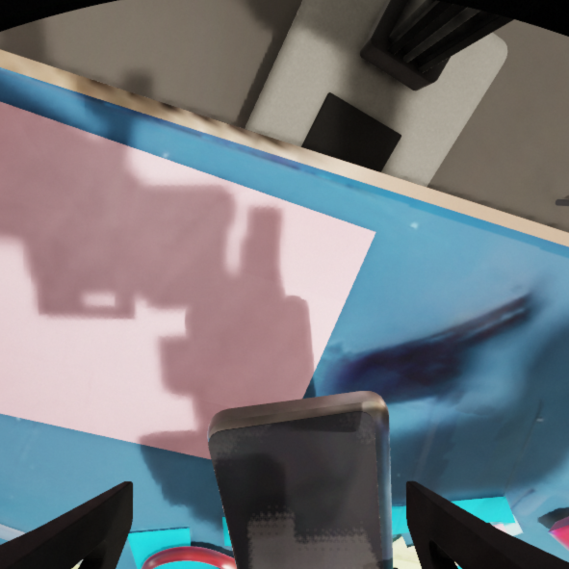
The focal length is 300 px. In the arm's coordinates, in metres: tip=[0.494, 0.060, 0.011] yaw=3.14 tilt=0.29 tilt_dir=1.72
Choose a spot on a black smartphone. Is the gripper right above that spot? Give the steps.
Black smartphone: at (278, 508)
Where the gripper would land: (268, 430)
Error right in the picture ~ 0.005 m
Error up in the picture ~ -0.044 m
Picture right, in the arm's axes = (cos(yaw), sin(yaw)) = (cos(3.14), sin(3.14)) = (-1.000, 0.002)
Picture up, in the arm's axes = (-sin(yaw), cos(yaw)) = (-0.002, -1.000)
Move = error right * picture right + error up * picture up = 0.005 * (-1.000, 0.002) + (-0.044) * (-0.002, -1.000) = (-0.005, 0.044) m
New position = tip + move = (0.494, 0.060) + (-0.005, 0.044) = (0.489, 0.104) m
Distance to move = sqrt((-0.005)**2 + 0.044**2) = 0.044 m
Lined up (within 0.02 m)? 0.044 >= 0.02, so no
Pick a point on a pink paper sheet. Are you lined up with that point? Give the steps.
Pink paper sheet: at (85, 309)
Where the gripper would land: (268, 430)
Error right in the picture ~ -0.119 m
Error up in the picture ~ 0.015 m
Picture right, in the arm's axes = (cos(yaw), sin(yaw)) = (cos(3.14), sin(3.14)) = (-1.000, 0.002)
Picture up, in the arm's axes = (-sin(yaw), cos(yaw)) = (-0.002, -1.000)
Move = error right * picture right + error up * picture up = -0.119 * (-1.000, 0.002) + 0.015 * (-0.002, -1.000) = (0.119, -0.015) m
New position = tip + move = (0.494, 0.060) + (0.119, -0.015) = (0.613, 0.045) m
Distance to move = sqrt(0.119**2 + (-0.015)**2) = 0.120 m
Lined up (within 0.02 m)? 0.120 >= 0.02, so no
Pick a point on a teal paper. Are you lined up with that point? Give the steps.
Teal paper: at (168, 540)
Where the gripper would land: (268, 430)
Error right in the picture ~ -0.087 m
Error up in the picture ~ -0.207 m
Picture right, in the arm's axes = (cos(yaw), sin(yaw)) = (cos(3.14), sin(3.14)) = (-1.000, 0.002)
Picture up, in the arm's axes = (-sin(yaw), cos(yaw)) = (-0.002, -1.000)
Move = error right * picture right + error up * picture up = -0.087 * (-1.000, 0.002) + (-0.207) * (-0.002, -1.000) = (0.087, 0.207) m
New position = tip + move = (0.494, 0.060) + (0.087, 0.207) = (0.581, 0.267) m
Distance to move = sqrt(0.087**2 + 0.207**2) = 0.225 m
Lined up (within 0.02 m)? 0.225 >= 0.02, so no
